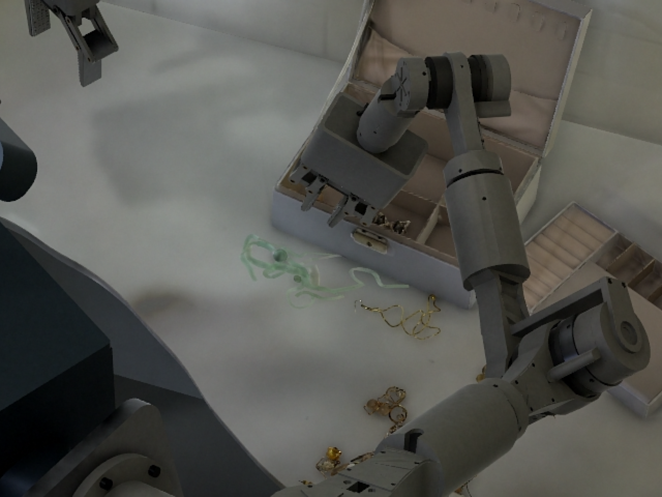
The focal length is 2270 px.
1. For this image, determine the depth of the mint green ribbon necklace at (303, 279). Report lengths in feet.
7.6
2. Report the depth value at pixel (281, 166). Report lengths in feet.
8.0
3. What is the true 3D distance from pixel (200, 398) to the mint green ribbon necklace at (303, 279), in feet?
2.8
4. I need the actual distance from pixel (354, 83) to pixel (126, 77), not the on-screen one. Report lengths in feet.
0.9
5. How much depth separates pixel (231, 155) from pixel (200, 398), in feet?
2.3
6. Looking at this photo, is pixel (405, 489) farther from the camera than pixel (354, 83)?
no
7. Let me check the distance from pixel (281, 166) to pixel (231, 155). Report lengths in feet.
0.2
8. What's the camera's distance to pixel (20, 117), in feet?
8.1
